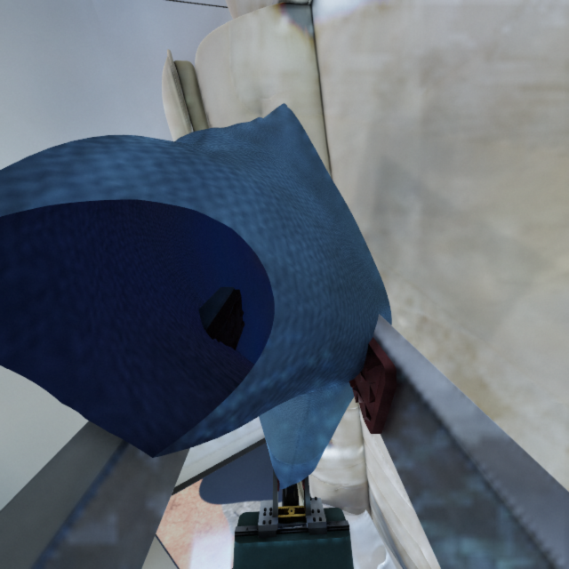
[request] Which is closest to the camera between the spot at pixel (340, 491) and the blue cushion at (114, 340)?
Options: the spot at pixel (340, 491) | the blue cushion at (114, 340)
[reply] the blue cushion at (114, 340)
[request] how far between the spot at pixel (489, 221) and the blue cushion at (114, 340)
Options: 90.3 cm | 43.4 cm
[reply] 43.4 cm
[request] For this image, determine the depth of the spot at pixel (358, 513).
Options: 117.1 cm | 60.1 cm
[reply] 117.1 cm
[request] I'm trying to figure out how much farther back the spot at pixel (519, 378) is than the spot at pixel (542, 178). Any idea?
Options: 7.5 cm | 5.2 cm | 2.5 cm | 3.6 cm
[reply] 7.5 cm
[request] Tell me if the spot at pixel (489, 221) is farther away than the spot at pixel (548, 84).
Options: Yes | No
[reply] Yes
[request] So how far away from us is the spot at pixel (527, 58) in this picture?
Options: 10.8 cm | 21.9 cm | 5.3 cm
[reply] 21.9 cm
